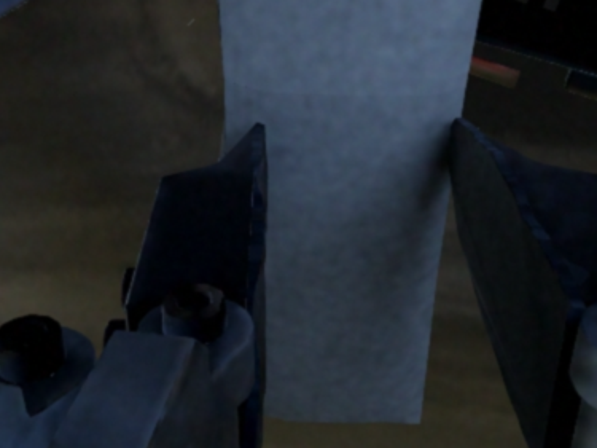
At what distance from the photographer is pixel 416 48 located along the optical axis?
0.12 m

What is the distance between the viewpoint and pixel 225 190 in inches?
3.67

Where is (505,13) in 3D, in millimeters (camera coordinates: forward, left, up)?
(318, -82, 83)

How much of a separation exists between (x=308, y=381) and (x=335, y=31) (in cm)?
6.6

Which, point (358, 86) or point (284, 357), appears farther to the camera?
point (284, 357)

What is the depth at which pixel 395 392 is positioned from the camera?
151 millimetres

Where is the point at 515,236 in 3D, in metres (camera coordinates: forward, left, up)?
(0.089, -0.024, -0.001)

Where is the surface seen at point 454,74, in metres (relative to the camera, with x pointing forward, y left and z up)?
(0.121, -0.023, 0.022)

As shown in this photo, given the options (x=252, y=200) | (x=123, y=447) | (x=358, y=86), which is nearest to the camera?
(x=123, y=447)

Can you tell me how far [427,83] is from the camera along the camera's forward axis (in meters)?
0.12

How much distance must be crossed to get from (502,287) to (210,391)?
0.04m

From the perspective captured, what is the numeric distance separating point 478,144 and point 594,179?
17mm

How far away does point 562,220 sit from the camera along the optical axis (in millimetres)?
86

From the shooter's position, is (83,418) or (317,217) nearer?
(83,418)

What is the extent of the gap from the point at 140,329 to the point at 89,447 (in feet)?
0.07

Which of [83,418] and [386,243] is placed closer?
[83,418]

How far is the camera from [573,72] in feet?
1.00

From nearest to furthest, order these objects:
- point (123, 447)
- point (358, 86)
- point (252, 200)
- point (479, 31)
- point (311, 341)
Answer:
point (123, 447), point (252, 200), point (358, 86), point (311, 341), point (479, 31)

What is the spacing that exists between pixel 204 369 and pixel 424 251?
8.1 cm

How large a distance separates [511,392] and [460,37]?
0.178 ft

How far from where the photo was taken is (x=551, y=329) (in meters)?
0.08

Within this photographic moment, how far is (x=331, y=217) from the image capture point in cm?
13.1

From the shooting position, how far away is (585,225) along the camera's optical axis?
8.5 cm
